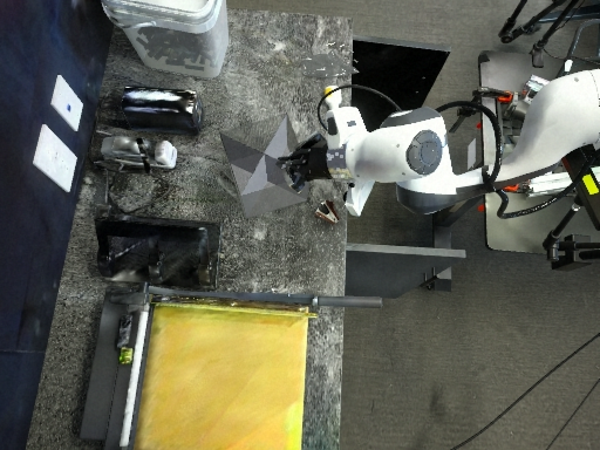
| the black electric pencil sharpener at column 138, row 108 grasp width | 11.1 cm |
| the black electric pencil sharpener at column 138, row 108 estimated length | 18.6 cm |
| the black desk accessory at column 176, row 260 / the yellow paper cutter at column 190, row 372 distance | 24.2 cm |
